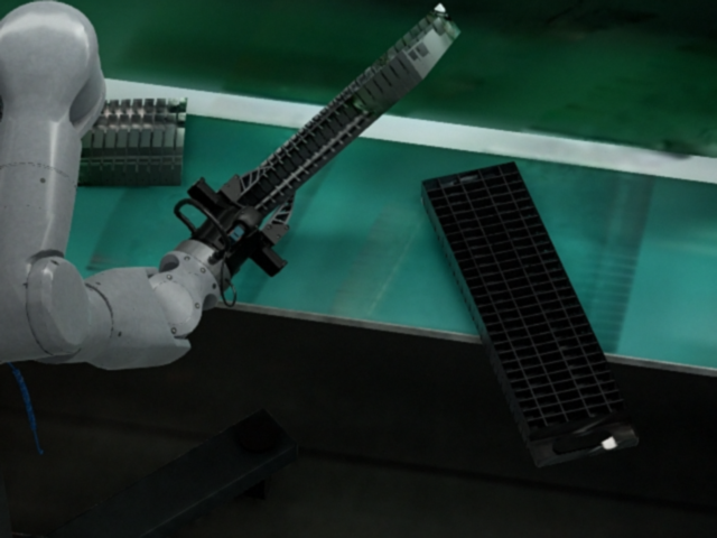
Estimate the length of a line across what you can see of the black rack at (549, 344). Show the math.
Physical size ≈ 13.3 cm
Opposite edges: (478, 334), (575, 292)
Apparent size = √((575 − 478)² + (334 − 292)²) = 106 px
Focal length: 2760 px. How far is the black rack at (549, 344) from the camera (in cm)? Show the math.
Distance from the camera = focal length × physical size / apparent size = 2760 × 13.3 / 106 = 346.3 cm
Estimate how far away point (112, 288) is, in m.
2.97
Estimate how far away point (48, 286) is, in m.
2.79
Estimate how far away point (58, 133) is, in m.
2.89
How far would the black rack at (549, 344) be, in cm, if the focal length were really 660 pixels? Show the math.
Distance from the camera = focal length × physical size / apparent size = 660 × 13.3 / 106 = 82.8 cm
